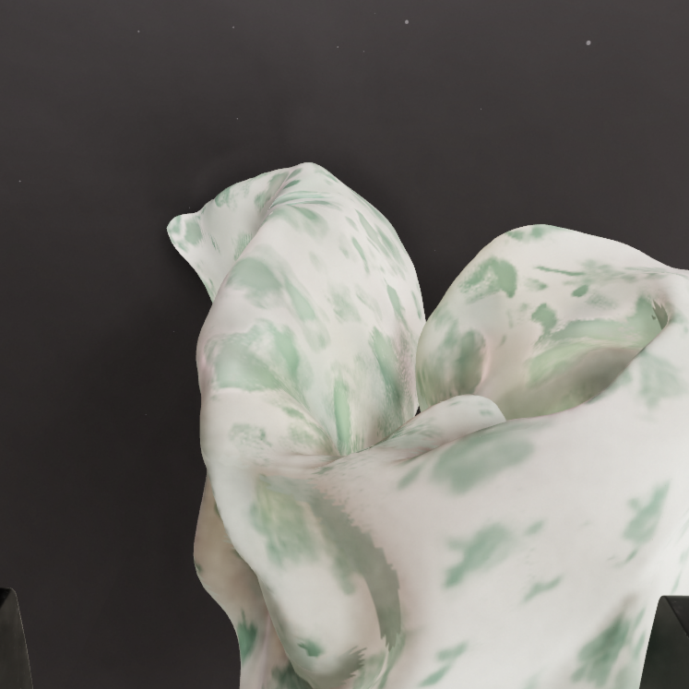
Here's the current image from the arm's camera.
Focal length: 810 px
(1) To center the gripper's aim on the point at 19,37, which vertical direction in the camera picture? Reply in plain English.
Solution: Up.
(2) How far in the gripper's pointing direction does the point at 19,37 lie beyond the fingertips? Reply in plain English.
Solution: That'd be 17.6 cm.
(3) In a straight line, how far is the point at 146,28 from the fingertips? Reply in plain English.
Solution: About 20.0 cm from the point at 146,28.
(4) Sideways adjustment for the point at 474,354? Reply in plain English.
Solution: Something like 3.0 cm to the right.
(5) Which way should the end effector shift to line up with the point at 19,37, left or right? Reply in plain English.
Solution: Left for the point at 19,37.
